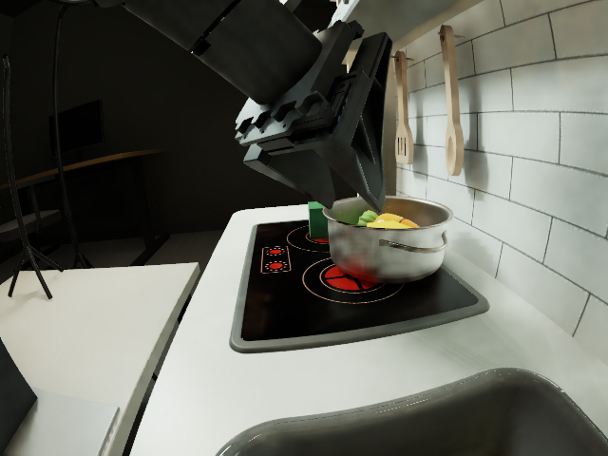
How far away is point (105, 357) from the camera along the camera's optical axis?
0.298 m

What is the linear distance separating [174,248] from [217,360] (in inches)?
78.93

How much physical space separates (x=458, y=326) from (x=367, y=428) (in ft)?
0.332

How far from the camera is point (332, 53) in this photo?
13.5 centimetres

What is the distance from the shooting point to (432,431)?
4.38 inches

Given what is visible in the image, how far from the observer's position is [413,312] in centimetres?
18.6

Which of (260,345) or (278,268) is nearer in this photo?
(260,345)

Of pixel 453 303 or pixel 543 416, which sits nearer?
pixel 543 416

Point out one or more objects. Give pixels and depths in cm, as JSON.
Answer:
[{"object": "wooden spoon", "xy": [455, 142], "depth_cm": 22.6}, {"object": "wooden slotted spatula", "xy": [403, 130], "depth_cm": 33.9}]

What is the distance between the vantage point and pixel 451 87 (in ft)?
0.714

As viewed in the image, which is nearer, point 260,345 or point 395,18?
point 260,345

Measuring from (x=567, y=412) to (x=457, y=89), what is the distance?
262mm

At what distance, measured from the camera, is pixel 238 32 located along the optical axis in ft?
0.375

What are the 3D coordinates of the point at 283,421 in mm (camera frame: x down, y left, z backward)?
(87, 9, -107)

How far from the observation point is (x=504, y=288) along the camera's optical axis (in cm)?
20.2

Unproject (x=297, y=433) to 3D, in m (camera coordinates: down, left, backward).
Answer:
(0.091, 0.003, -0.104)

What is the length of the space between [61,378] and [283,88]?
42.6cm

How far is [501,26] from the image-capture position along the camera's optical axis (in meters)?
0.154
